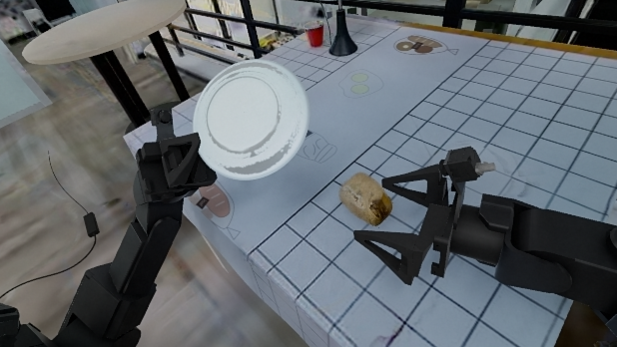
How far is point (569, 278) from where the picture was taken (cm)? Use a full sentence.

The photo places point (569, 278) at a depth of 28.7 cm.

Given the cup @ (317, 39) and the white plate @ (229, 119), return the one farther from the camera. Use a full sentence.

Comparing how far the cup @ (317, 39) and the white plate @ (229, 119) are from the camera, the farther is the cup.

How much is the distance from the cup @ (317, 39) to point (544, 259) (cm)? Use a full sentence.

A straight line from the cup @ (317, 39) to point (544, 259) would be 97.0 cm long.

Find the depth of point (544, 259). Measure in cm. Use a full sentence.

The range from the camera to point (544, 259) is 29.8 cm.

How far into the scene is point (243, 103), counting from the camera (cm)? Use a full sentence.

From the viewpoint of this photo, point (243, 103) is 36.2 cm away.

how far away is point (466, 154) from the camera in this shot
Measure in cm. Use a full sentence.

The z-distance from the camera to point (466, 154) is 29.8 cm.

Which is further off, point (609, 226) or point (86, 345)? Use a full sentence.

Depth comparison of point (609, 226) and point (86, 345): the farther is point (86, 345).

